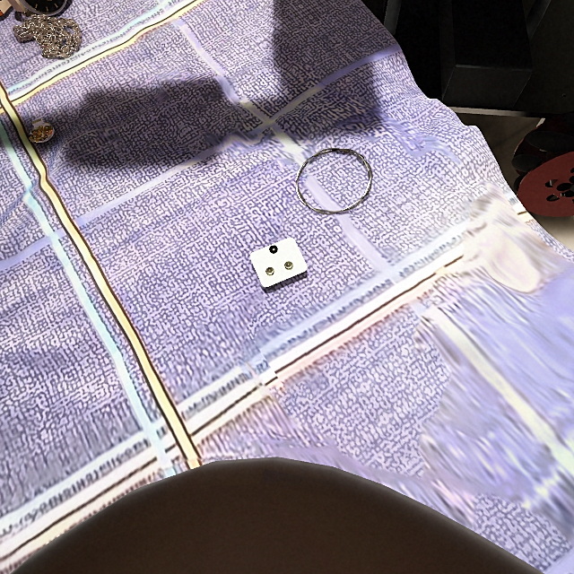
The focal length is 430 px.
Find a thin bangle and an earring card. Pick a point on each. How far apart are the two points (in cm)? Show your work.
Thin bangle: pixel (365, 194), depth ≈ 28.1 cm
Earring card: pixel (291, 260), depth ≈ 26.2 cm
Offset in the image plane ≈ 6.6 cm
Depth offset = 28.1 - 26.2 = 1.9 cm
Total distance = √(offset in the image plane² + depth offset²) = √(6.6² + 1.9²) = 6.9 cm
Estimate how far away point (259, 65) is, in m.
0.333
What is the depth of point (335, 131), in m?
0.299
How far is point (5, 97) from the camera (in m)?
0.350
